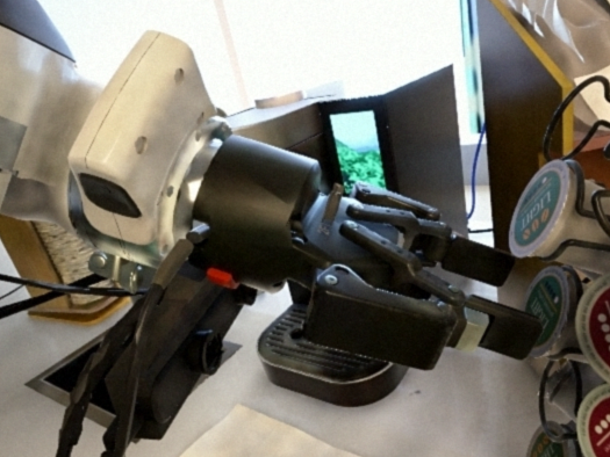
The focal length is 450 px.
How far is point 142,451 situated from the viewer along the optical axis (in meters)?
0.53

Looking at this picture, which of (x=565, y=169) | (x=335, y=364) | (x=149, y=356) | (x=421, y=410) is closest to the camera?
(x=565, y=169)

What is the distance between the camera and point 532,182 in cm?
22.4

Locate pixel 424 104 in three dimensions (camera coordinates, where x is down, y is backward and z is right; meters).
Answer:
(-0.150, -0.534, 0.146)

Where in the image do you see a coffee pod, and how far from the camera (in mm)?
(545, 222), 195 mm

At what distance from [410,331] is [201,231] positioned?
0.333ft

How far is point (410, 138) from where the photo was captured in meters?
0.51

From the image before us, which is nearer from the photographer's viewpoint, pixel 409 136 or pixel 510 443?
pixel 510 443

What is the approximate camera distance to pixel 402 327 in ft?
0.58

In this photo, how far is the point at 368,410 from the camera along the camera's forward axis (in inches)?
19.83

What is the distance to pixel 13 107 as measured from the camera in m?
0.17

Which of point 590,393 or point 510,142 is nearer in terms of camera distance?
point 590,393

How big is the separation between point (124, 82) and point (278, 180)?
7.6cm

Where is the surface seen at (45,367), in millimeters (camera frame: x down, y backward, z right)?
(222, -753, -412)

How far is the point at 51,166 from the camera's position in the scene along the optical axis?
208 millimetres

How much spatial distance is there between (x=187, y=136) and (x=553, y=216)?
0.17m

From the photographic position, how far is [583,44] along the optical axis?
0.37 m

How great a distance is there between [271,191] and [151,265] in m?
0.07
